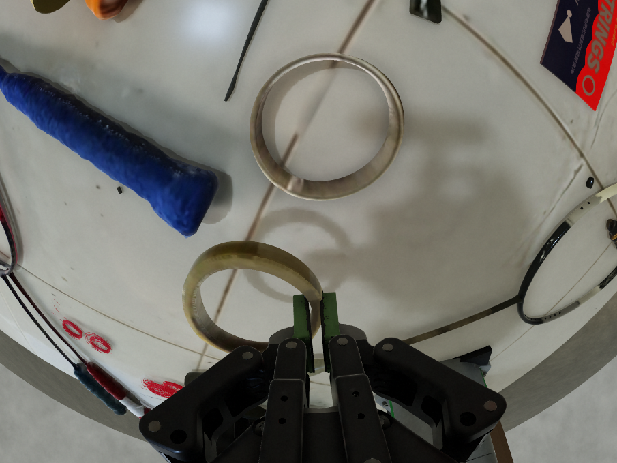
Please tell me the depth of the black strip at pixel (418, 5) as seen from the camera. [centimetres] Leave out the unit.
11.6

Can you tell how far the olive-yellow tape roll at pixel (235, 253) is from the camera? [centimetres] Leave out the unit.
12.9

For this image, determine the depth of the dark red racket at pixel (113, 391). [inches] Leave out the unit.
15.3

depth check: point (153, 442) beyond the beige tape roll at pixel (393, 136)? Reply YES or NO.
NO

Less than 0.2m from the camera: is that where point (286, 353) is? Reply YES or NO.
YES

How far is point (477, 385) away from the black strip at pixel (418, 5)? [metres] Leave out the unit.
0.186

